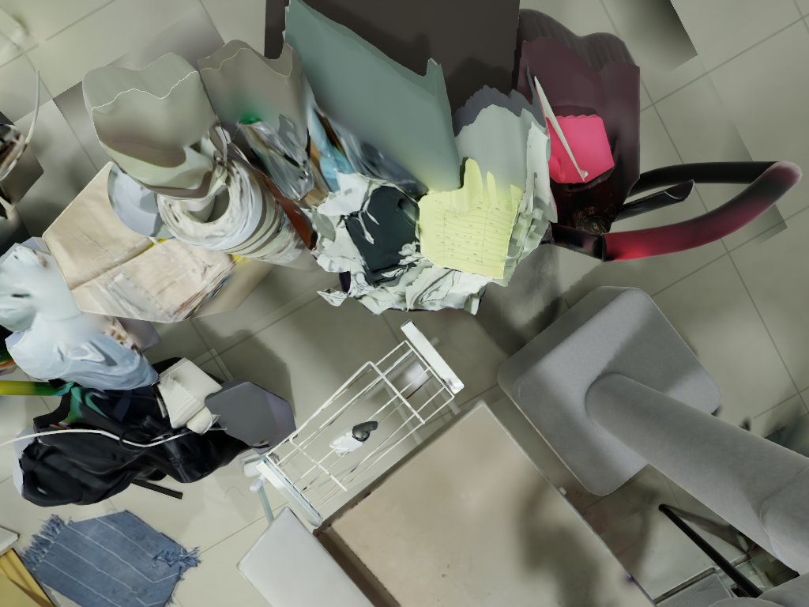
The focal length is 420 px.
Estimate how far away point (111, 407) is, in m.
1.210
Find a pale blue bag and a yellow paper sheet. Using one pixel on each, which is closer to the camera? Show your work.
Pale blue bag: pixel (41, 348), depth ≈ 111.9 cm
Yellow paper sheet: pixel (472, 234), depth ≈ 66.6 cm
Compare the depths: 66.6 < 111.9
Answer: yellow paper sheet
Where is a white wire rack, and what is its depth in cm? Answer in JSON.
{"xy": [295, 495], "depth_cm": 66.4}
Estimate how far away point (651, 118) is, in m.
1.492
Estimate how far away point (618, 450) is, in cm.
129.9
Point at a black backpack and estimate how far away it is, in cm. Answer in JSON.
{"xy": [98, 478], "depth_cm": 121.9}
